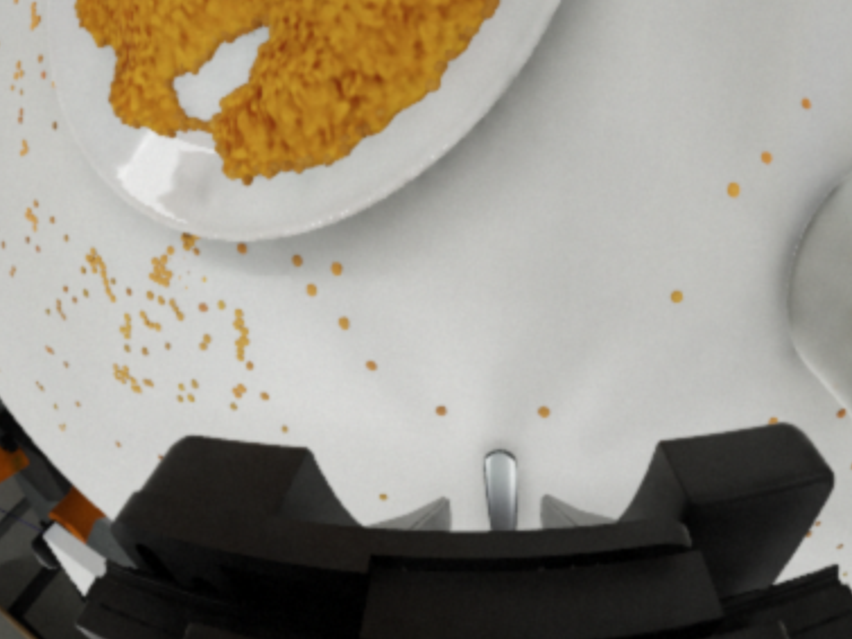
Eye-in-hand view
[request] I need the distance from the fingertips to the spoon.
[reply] 0.019m
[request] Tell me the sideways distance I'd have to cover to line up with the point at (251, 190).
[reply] 0.070m left
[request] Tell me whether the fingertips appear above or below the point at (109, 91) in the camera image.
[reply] Below
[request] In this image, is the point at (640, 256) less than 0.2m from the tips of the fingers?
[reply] Yes
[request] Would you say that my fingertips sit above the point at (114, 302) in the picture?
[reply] No
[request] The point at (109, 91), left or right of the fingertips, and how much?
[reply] 0.134m left
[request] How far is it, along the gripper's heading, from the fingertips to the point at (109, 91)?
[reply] 0.028m
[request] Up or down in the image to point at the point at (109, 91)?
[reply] Up
